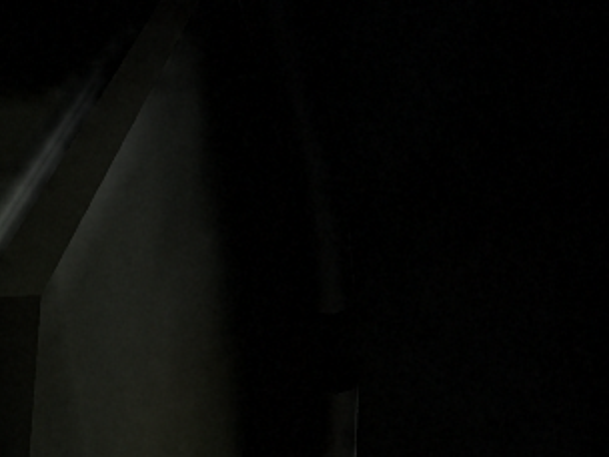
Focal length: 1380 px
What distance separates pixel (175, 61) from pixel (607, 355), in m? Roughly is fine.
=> 0.03 m
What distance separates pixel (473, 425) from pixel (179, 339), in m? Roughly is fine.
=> 0.02 m
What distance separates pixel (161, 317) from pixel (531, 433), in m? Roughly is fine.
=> 0.03 m
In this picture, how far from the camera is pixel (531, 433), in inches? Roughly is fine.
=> 3 in
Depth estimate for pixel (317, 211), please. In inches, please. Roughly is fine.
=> 3 in
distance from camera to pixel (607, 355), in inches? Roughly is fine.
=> 3 in
